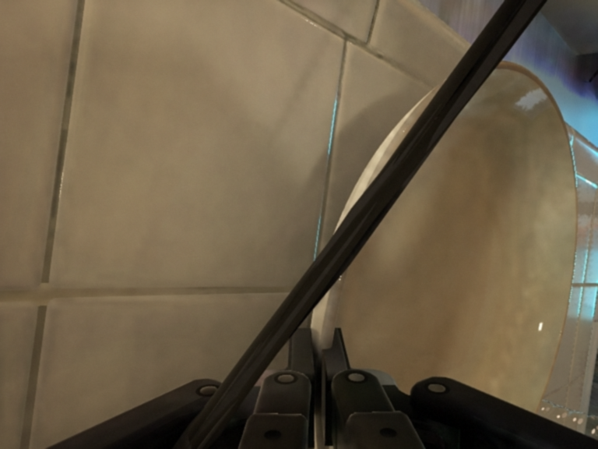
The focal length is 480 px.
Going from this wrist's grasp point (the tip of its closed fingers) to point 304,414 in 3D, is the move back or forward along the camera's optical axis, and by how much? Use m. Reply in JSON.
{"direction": "back", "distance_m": 0.062}

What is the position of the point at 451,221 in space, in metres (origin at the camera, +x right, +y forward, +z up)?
(0.074, 0.235, 0.001)

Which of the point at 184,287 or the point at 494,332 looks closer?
the point at 184,287

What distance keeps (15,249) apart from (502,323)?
10.23 inches

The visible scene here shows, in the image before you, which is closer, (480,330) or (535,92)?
(535,92)

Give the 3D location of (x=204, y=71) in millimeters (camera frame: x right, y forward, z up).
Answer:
(-32, 163, 52)

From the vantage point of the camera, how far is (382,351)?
21.1cm

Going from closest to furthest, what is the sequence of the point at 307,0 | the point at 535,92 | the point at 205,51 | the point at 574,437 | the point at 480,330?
1. the point at 574,437
2. the point at 205,51
3. the point at 307,0
4. the point at 535,92
5. the point at 480,330

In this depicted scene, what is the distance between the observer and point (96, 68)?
0.14 meters

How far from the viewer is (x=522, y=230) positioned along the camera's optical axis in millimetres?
283

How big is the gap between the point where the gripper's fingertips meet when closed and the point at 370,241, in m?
0.05

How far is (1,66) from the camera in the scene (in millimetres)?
121

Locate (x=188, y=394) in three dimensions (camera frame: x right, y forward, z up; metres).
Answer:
(-0.025, 0.111, -0.039)

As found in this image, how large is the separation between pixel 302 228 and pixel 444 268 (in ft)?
0.26

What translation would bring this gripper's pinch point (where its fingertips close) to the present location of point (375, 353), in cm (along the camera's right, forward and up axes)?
(2.7, 4.3, -1.1)

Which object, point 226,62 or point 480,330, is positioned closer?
point 226,62

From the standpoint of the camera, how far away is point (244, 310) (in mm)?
187

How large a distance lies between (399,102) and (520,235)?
0.11m

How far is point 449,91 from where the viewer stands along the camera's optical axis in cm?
8.3

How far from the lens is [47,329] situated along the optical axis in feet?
0.45

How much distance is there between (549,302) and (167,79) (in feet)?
0.84

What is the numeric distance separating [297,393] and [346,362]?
2.8 centimetres

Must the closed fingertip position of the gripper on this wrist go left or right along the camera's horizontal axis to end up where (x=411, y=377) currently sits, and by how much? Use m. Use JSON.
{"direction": "right", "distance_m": 0.048}

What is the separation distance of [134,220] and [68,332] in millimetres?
38

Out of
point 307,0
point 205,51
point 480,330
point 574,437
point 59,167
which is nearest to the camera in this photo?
point 574,437

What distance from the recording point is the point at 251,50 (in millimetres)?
176

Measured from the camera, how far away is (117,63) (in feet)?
0.47
